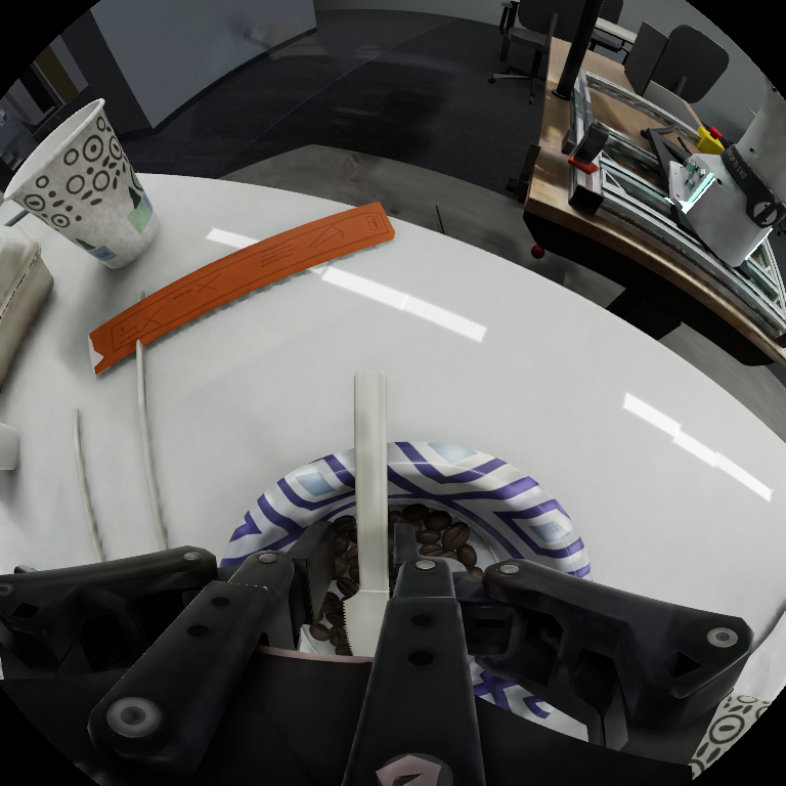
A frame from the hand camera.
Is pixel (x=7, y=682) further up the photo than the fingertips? no
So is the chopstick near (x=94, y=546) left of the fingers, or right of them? left
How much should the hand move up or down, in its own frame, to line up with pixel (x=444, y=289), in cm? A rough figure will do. up: 12
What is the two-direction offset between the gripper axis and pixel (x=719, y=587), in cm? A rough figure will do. right: 24, down: 8
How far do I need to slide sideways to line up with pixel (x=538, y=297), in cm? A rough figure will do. right: 10
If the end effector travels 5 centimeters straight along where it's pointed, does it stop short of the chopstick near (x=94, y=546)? no
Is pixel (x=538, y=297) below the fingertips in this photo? no
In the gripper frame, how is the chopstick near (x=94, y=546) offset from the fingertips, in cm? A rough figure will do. left: 17, down: 4, forward: 2
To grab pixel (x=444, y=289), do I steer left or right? right
